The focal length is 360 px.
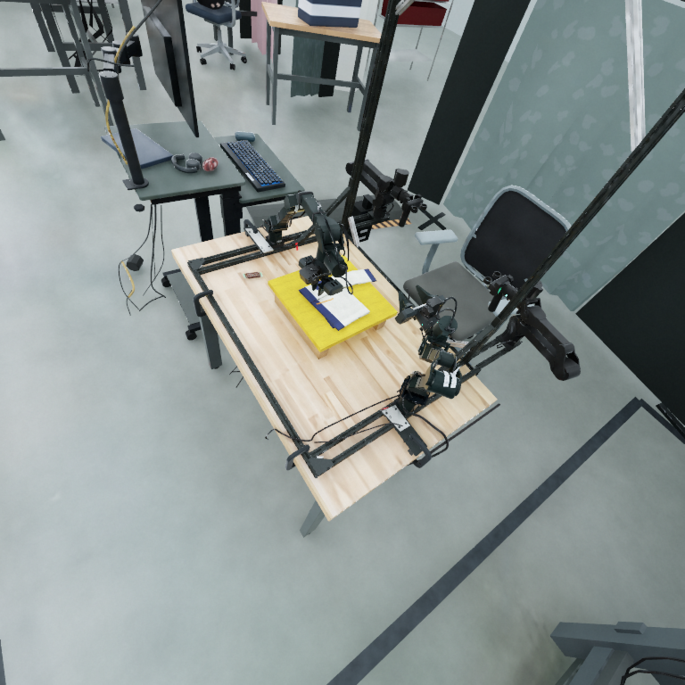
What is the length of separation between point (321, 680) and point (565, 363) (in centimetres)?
158.6

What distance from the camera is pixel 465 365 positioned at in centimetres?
143.9

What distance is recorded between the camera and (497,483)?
6.889 ft

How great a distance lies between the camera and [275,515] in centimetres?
178.6

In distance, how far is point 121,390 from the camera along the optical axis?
6.605ft

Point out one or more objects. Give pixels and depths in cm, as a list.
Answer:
- yellow wooden platform [310, 331]: 126.1 cm
- keyboard [253, 160]: 185.8 cm

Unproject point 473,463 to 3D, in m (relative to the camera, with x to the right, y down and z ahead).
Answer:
(0.781, 0.722, 2.147)

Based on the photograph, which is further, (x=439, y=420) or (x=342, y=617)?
(x=342, y=617)

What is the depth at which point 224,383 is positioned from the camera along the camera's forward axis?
2.150 metres

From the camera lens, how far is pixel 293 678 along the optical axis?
4.772 ft

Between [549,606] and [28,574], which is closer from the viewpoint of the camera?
[28,574]

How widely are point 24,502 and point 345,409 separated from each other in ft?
5.208

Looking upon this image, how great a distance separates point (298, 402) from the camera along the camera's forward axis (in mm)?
1209

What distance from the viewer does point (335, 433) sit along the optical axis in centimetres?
117.1

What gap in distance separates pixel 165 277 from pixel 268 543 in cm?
177.7

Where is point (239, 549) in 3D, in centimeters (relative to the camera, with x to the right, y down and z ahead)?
(-48.0, 96.7, 167.6)

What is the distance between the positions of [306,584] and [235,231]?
1729mm

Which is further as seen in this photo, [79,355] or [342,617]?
[79,355]
